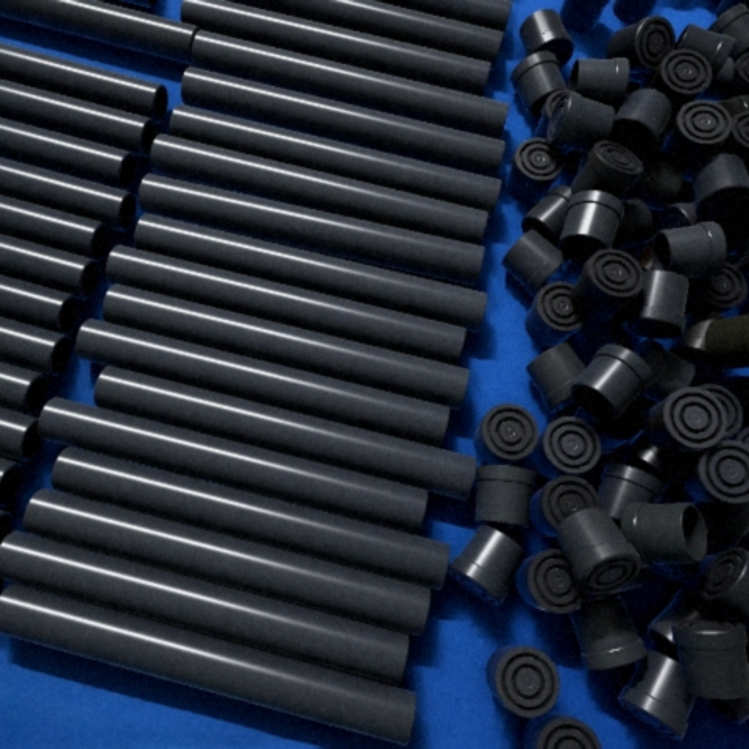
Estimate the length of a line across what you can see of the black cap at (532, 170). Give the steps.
Physical size ≈ 3.1 cm
Endpoints: (512, 160), (555, 182)
Size in the image = √((555 − 512)² + (182 − 160)²) = 48 px
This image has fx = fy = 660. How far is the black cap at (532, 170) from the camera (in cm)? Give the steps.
Depth = focal length × physical size ÷ size in the image = 660 × 3.1 ÷ 48 = 42.6 cm
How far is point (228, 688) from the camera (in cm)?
33.0
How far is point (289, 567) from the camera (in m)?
0.35
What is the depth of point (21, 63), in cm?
44.0
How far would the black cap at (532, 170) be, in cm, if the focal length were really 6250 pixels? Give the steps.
Depth = focal length × physical size ÷ size in the image = 6250 × 3.1 ÷ 48 = 403.6 cm
